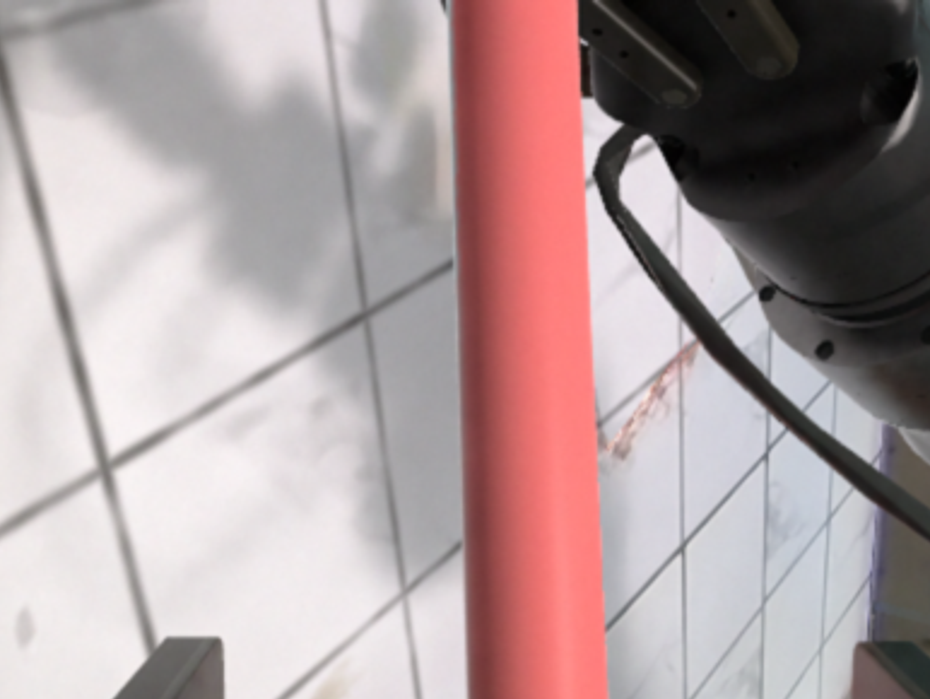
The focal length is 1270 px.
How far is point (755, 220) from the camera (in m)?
0.307
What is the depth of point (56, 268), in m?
0.418
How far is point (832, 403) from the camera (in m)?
1.129
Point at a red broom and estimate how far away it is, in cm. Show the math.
Location: (504, 266)
Edge pixels: (457, 435), (597, 431)
Apparent size = √((597 - 457)² + (435 - 431)²) = 140 px
Physical size ≈ 2.4 cm
Depth = focal length · physical size / apparent size = 1270 · 2.4 / 140 = 21.8 cm
